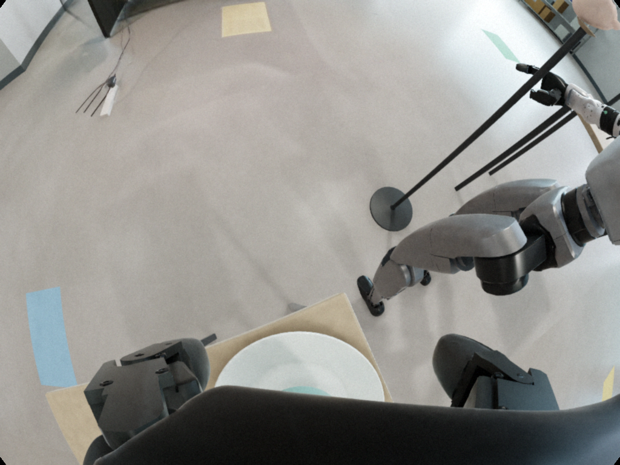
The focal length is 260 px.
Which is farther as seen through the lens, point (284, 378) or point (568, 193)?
point (568, 193)

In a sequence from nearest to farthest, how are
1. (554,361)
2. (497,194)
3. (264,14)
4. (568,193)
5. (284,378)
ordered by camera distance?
(284,378) → (568,193) → (497,194) → (554,361) → (264,14)

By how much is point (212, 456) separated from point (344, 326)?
197 mm

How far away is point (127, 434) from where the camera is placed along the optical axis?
0.066 feet

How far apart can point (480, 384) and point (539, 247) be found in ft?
1.24

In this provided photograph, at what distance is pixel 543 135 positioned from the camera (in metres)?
0.76

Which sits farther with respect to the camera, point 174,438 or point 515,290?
point 515,290

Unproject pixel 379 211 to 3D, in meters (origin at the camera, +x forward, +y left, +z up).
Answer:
(1.007, -0.274, 0.082)

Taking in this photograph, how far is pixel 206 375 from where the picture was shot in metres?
0.09

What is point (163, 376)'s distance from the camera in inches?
1.76

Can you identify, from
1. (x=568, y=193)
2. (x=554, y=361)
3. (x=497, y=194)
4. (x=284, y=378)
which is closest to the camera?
(x=284, y=378)

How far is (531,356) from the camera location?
3.070 ft

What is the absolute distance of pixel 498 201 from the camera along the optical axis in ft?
1.61

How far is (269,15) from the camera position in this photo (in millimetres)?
1296

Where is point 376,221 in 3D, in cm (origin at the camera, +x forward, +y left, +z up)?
(100.1, -25.7, 4.1)

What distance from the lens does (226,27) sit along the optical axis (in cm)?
122.9

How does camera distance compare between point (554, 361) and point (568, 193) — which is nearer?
point (568, 193)

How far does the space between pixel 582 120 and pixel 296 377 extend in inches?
36.10

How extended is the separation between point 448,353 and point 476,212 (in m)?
0.61

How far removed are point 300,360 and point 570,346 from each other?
1.94m

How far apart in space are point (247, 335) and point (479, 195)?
0.62 meters

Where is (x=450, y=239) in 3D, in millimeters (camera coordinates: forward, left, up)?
(390, -230, -11)

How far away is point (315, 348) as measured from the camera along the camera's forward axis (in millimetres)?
185
